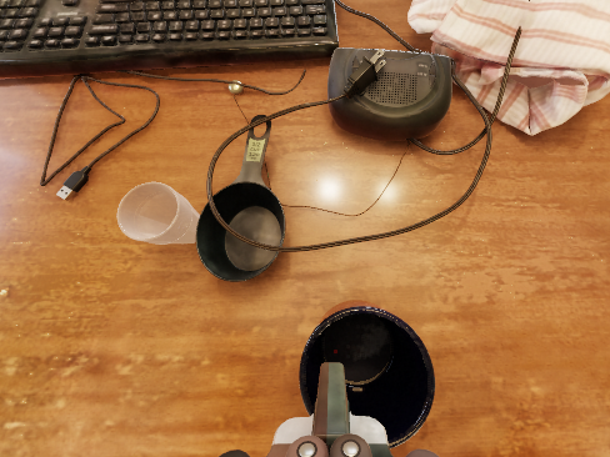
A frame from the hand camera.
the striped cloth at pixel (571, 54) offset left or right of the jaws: 0.220 m right
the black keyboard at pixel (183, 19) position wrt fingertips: 0.185 m left, 0.295 m up and 0.237 m forward
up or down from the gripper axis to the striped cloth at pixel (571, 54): up
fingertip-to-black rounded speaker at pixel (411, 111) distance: 0.248 m
